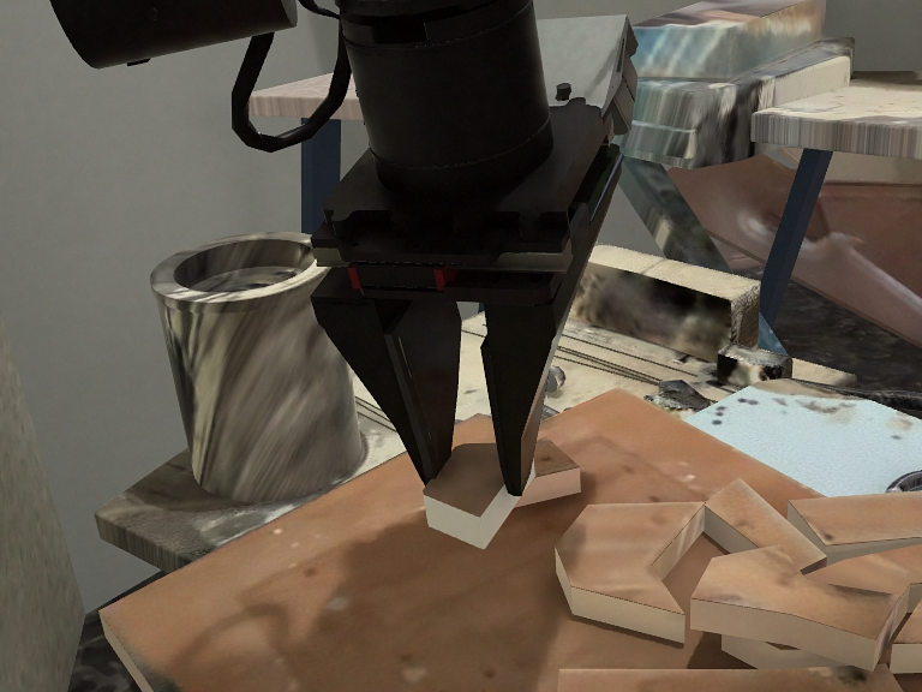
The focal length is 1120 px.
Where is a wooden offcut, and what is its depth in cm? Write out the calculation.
Pixel: (598, 552)
Opposite edges: (554, 548), (672, 568)
Span in the image = sqrt((672 - 554)^2 + (568 - 548)^2) = 120 px
Physical span ≈ 4.5 cm
Depth = focal length * physical span / span in the image = 1120 * 4.5 / 120 = 42.0 cm
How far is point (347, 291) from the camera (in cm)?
34.5
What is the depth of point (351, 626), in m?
0.41
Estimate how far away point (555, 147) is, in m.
0.35
